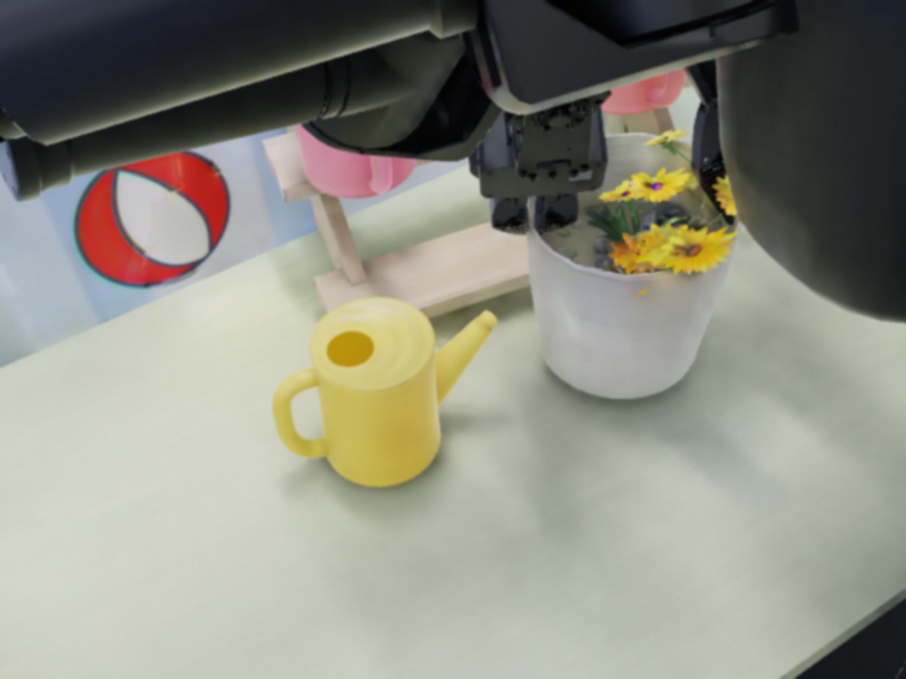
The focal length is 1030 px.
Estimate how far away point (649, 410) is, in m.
0.858
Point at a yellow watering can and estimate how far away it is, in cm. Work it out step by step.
Pixel: (390, 444)
Endpoints: (334, 468), (409, 304)
Span in pixels = sqrt((409 - 334)**2 + (468 - 304)**2) = 180 px
Actual span ~ 14.7 cm
Distance from the camera = focal length * actual span / span in pixels = 1030 * 14.7 / 180 = 84.1 cm
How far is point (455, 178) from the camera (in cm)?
108.2
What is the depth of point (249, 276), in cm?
99.8
